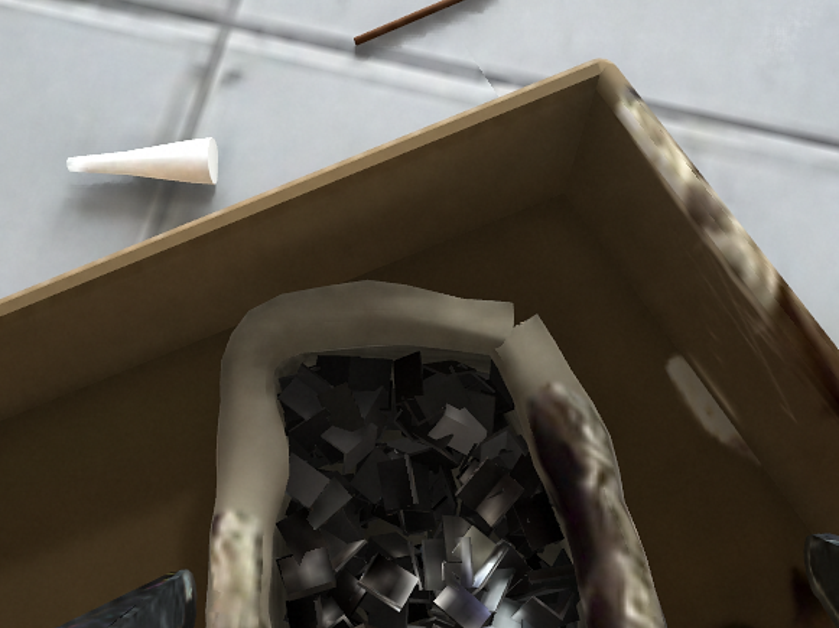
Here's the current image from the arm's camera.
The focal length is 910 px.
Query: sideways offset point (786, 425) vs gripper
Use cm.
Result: 6.3 cm right, roughly.
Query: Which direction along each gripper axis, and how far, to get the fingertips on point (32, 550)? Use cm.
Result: It's 10.5 cm left, 3.3 cm down and 7.7 cm forward in the gripper's frame.
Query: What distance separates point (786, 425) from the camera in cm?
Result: Maybe 18.3 cm.
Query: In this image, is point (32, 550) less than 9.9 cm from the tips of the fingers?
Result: No.
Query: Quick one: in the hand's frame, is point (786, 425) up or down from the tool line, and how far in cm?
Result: Target offset 0.6 cm up.
